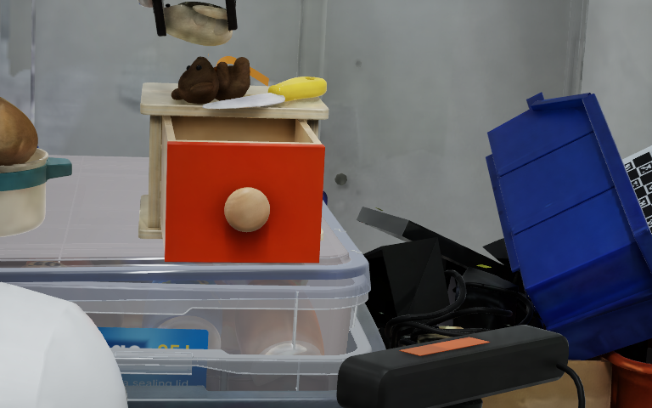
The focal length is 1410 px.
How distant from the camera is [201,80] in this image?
1101 mm

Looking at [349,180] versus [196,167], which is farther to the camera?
[349,180]

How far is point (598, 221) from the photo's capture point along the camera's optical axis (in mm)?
1316

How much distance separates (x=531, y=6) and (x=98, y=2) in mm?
692

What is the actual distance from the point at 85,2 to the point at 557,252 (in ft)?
3.637

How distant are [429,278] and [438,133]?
3.119 feet

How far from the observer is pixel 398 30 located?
2.256 m

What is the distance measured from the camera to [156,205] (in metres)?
1.122

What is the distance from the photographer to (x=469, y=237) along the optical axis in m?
2.343

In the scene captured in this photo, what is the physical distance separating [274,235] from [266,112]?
0.122 meters

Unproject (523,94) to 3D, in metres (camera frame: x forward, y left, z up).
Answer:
(2.306, -0.324, 0.179)

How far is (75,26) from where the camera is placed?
218.5 centimetres

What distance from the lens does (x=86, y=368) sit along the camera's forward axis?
1.520 ft

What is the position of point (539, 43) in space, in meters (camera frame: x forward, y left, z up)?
(2.293, -0.348, 0.261)

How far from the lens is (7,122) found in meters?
1.069

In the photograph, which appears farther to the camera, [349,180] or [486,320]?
[349,180]

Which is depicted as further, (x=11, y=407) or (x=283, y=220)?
(x=283, y=220)
